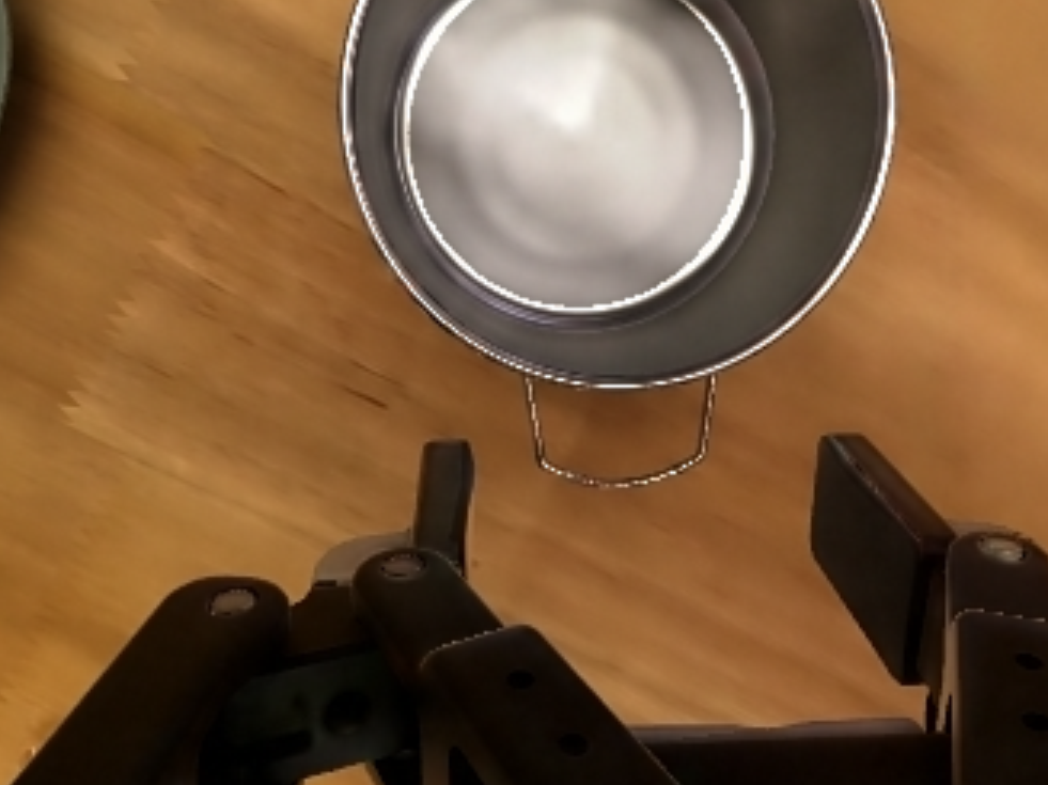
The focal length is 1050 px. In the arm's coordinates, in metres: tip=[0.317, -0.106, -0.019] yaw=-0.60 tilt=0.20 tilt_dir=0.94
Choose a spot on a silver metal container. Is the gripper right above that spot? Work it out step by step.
Silver metal container: at (645, 187)
Where the gripper would land: (582, 398)
Error right in the image ~ 0.015 m
Error up in the image ~ 0.050 m
Image right, in the arm's axes = (cos(yaw), sin(yaw)) = (cos(-0.60), sin(-0.60)) = (0.825, -0.565)
Image up, in the arm's axes = (-sin(yaw), cos(yaw)) = (0.565, 0.825)
Move = error right * image right + error up * image up = 0.015 * (0.825, -0.565) + 0.050 * (0.565, 0.825) = (0.041, 0.033) m
New position = tip + move = (0.317, -0.106) + (0.041, 0.033) = (0.358, -0.073) m
Distance to move = sqrt(0.041**2 + 0.033**2) = 0.053 m
Lined up (within 0.02 m)? 0.053 >= 0.02, so no
